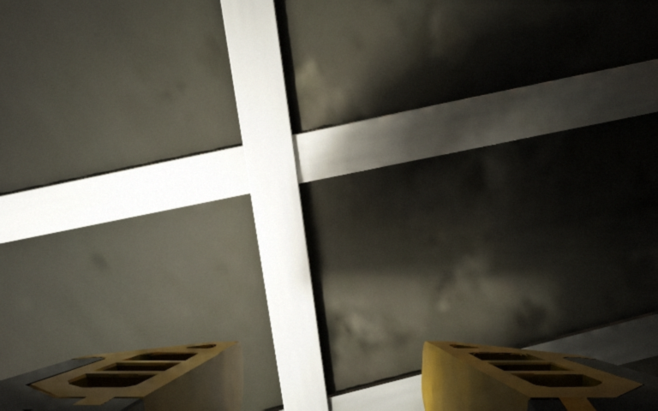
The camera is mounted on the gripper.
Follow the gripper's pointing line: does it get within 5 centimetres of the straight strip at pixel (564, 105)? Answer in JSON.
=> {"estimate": false}
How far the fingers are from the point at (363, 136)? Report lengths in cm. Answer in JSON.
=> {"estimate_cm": 6.3}
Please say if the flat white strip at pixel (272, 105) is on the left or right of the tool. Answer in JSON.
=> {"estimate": "left"}
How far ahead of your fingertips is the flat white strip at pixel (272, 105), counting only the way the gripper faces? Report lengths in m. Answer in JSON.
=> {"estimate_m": 0.035}
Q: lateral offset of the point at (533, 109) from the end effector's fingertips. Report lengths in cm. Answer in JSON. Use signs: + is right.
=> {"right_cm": 5.6}
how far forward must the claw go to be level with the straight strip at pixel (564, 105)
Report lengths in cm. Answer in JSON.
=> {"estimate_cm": 3.6}
